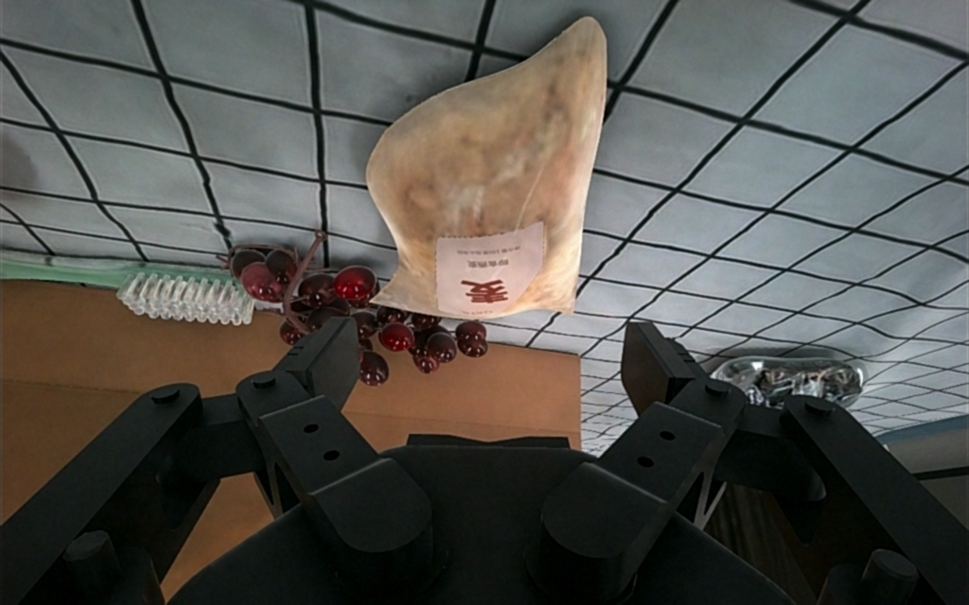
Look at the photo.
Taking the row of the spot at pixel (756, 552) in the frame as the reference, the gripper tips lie above it.
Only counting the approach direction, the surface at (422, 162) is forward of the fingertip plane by 1.1 centimeters.
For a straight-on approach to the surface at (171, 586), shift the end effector 16.2 centimeters to the left and 15.3 centimeters down.
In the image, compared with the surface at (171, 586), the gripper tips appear higher.
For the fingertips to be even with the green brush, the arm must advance 9.5 centimeters.
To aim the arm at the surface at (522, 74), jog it 0.9 centimeters to the right and 8.1 centimeters up.
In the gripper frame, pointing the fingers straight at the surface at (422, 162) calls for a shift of 2.2 centimeters to the left and 5.6 centimeters up.
